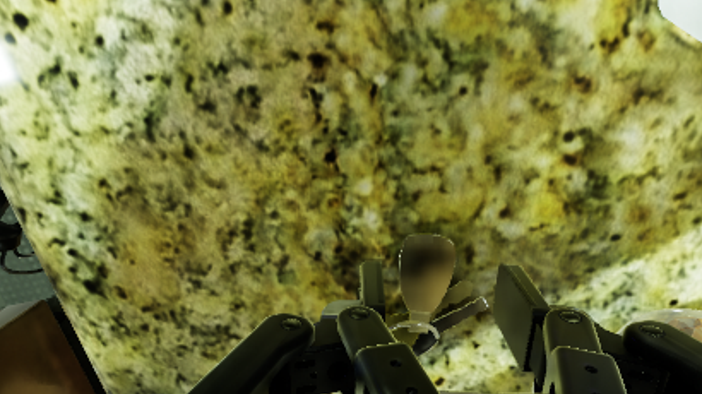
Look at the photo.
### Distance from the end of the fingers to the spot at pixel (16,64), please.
19.2cm

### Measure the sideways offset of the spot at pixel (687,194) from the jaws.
10.9cm right

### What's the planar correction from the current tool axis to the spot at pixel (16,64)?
17.1cm left, 7.8cm up

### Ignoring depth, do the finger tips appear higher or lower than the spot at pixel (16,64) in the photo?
lower

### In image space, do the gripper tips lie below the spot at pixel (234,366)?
no

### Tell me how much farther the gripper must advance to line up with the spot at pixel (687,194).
3.7cm

